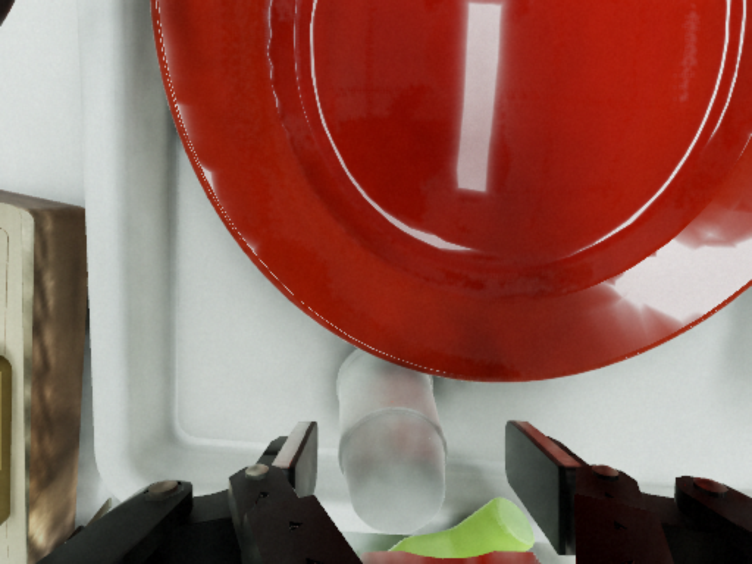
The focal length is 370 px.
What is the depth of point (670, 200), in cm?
15.8
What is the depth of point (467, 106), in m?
0.15
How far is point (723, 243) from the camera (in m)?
0.15
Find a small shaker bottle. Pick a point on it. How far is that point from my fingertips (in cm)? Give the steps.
Where the fingertips would meet: pixel (409, 445), depth ≈ 13.6 cm
Small shaker bottle: pixel (369, 389), depth ≈ 13.9 cm
Forward = object depth − fingertip depth = 13.9 − 13.6 = 0.3 cm
Right of the fingertips ≈ -1.5 cm
Down from the fingertips ≈ -1.9 cm
Straight-line distance = √(forward² + right² + down²) = √(0.3² + (-1.5)² + (-1.9)²) = 2.4 cm
